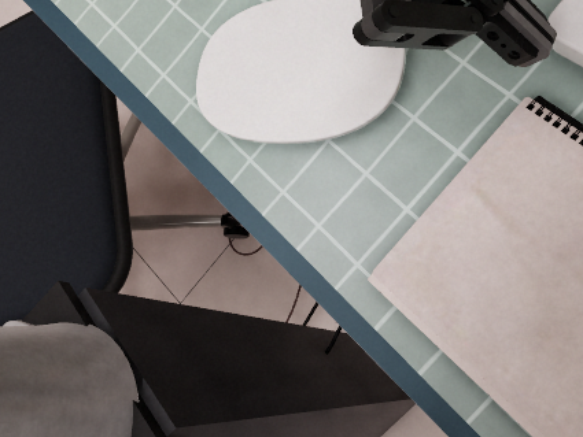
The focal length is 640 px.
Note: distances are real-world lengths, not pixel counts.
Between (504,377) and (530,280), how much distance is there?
57 millimetres

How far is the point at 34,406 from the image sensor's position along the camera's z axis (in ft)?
1.29

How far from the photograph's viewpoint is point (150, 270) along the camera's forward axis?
1.39 m

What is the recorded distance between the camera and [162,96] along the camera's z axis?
520 millimetres

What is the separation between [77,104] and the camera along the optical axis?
0.95 m

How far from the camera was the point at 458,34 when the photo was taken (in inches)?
12.18

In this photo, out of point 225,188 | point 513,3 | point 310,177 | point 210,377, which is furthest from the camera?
point 210,377

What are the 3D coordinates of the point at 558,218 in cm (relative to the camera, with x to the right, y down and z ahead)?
(15.2, 0.0, 35.8)

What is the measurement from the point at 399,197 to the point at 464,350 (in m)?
0.11

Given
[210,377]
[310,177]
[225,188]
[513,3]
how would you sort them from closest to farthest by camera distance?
[513,3], [310,177], [225,188], [210,377]

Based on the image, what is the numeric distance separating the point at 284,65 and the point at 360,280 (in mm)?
166

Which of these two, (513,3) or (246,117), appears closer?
(513,3)

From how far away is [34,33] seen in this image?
1020 millimetres

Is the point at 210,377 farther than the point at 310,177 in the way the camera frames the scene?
Yes

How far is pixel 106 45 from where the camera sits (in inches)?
22.03

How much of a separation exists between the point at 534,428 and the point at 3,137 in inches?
35.53

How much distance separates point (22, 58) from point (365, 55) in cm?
76.0

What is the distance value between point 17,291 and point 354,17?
686mm

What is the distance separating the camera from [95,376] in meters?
0.44

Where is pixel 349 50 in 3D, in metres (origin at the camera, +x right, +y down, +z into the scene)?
(0.040, -0.116, 0.442)

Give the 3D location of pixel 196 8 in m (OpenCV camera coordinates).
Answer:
(-0.076, -0.169, 0.524)

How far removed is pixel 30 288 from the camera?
2.982 ft

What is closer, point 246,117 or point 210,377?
point 246,117
